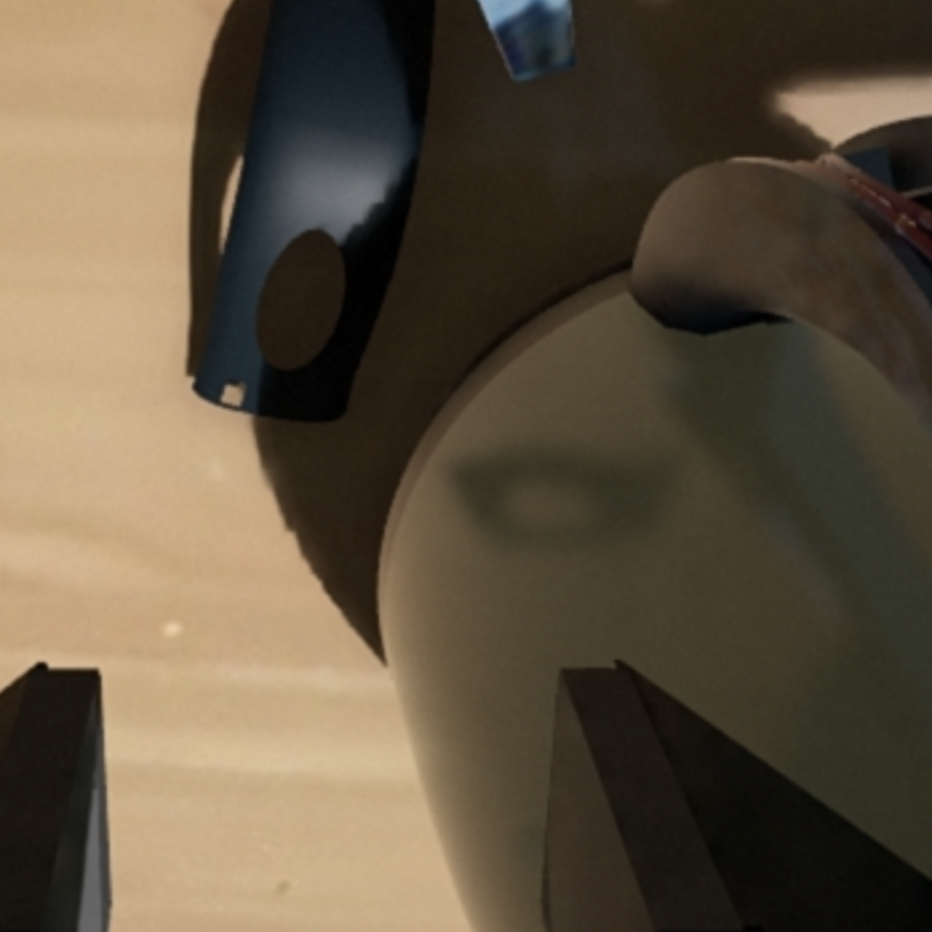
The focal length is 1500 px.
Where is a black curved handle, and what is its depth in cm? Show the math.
Location: (313, 166)
Edge pixels: (243, 163), (411, 196)
Apparent span = sqrt((411 - 243)**2 + (196 - 163)**2) = 171 px
Real span ~ 3.2 cm
Depth = focal length * real span / apparent span = 1500 * 3.2 / 171 = 28.1 cm
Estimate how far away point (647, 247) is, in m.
0.26
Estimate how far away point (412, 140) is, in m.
0.28
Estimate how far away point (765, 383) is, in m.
0.24
